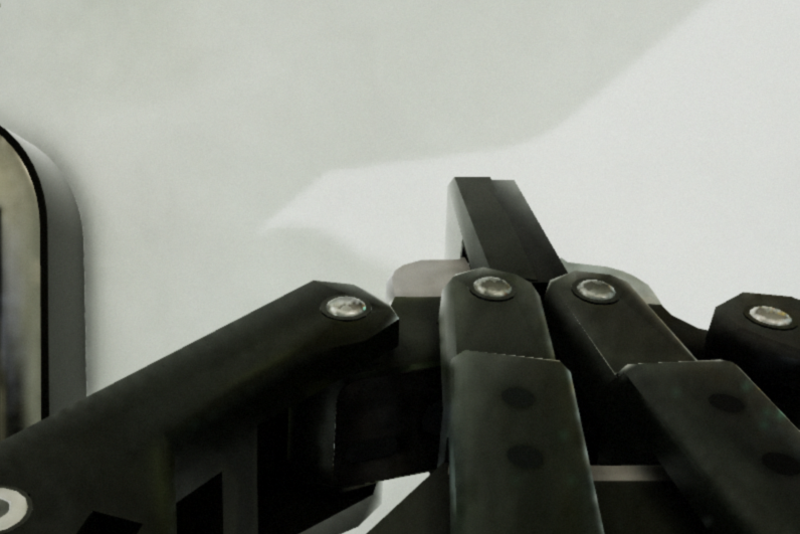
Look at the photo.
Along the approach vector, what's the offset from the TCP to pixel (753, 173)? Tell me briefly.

0.21 metres along the approach axis.

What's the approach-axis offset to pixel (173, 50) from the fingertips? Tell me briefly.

0.29 metres or so.

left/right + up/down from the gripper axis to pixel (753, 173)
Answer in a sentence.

In the gripper's own frame, pointing the fingers straight at pixel (753, 173) calls for a shift of 0.14 metres to the right and 0.07 metres down.

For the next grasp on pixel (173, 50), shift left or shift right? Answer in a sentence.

Pretty sure it's left.

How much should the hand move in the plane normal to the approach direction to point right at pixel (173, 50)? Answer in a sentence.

Move 0.08 metres to the left and 0.05 metres down.

